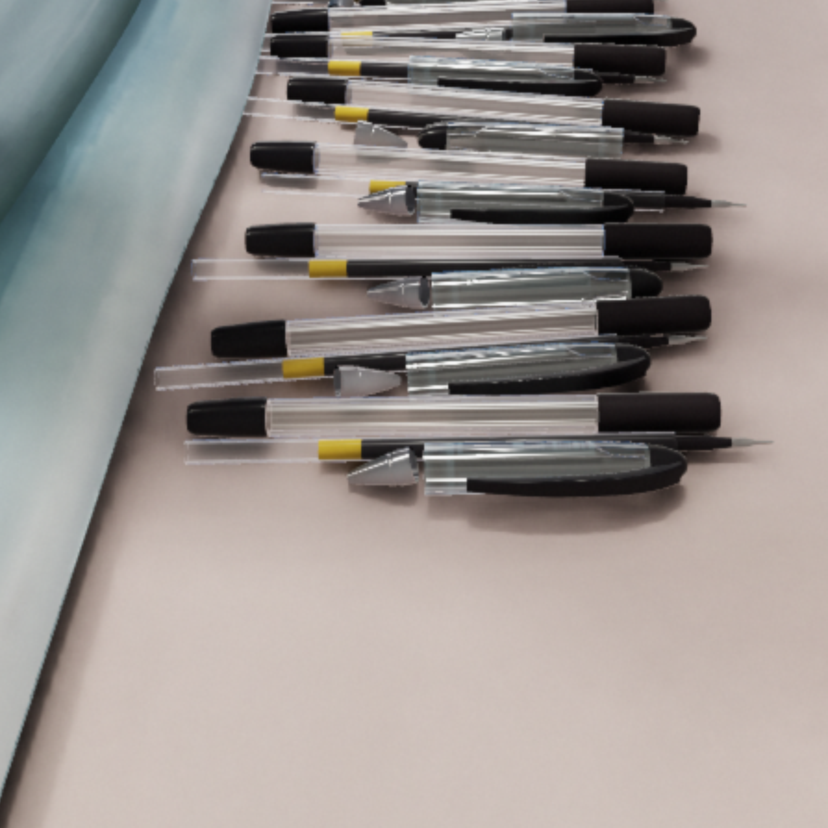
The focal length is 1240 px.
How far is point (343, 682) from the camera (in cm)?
25.2
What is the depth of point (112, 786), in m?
0.237
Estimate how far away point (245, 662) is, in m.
0.255
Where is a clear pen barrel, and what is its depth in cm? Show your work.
Pixel: (384, 91)
Edges: (287, 87), (700, 122)
Size in the image = √((700 − 287)² + (122 − 87)²) = 414 px
True size ≈ 12.4 cm
Distance from the camera = focal length × true size ÷ size in the image = 1240 × 12.4 ÷ 414 = 37.1 cm
